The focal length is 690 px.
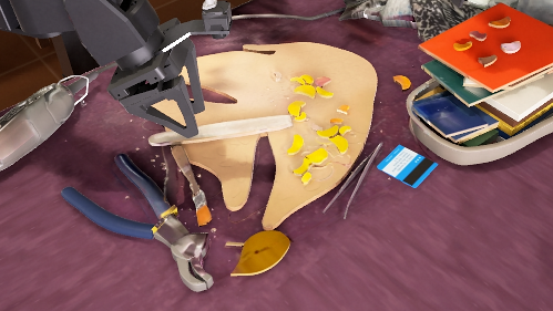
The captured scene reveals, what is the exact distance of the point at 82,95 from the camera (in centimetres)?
93.8

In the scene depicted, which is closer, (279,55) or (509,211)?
(509,211)

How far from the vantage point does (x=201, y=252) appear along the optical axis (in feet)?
2.369

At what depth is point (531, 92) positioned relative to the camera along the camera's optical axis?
811 millimetres

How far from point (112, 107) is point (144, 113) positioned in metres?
0.224

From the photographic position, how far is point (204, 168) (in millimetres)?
825

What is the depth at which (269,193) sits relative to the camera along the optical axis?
0.793 meters

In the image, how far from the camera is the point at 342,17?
3.373ft

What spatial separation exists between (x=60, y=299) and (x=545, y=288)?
487mm

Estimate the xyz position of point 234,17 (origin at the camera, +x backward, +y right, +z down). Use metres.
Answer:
(-1.044, -0.064, -0.210)

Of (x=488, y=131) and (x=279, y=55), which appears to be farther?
(x=279, y=55)

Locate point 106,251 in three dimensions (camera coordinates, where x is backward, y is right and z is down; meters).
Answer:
(-0.745, -0.183, 0.104)

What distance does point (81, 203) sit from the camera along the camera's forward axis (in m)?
0.780

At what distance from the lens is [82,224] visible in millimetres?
775

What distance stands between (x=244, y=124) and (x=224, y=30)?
208 mm

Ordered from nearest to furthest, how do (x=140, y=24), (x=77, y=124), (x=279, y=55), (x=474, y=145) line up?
(x=140, y=24) → (x=474, y=145) → (x=77, y=124) → (x=279, y=55)

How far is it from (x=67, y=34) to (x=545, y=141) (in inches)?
28.44
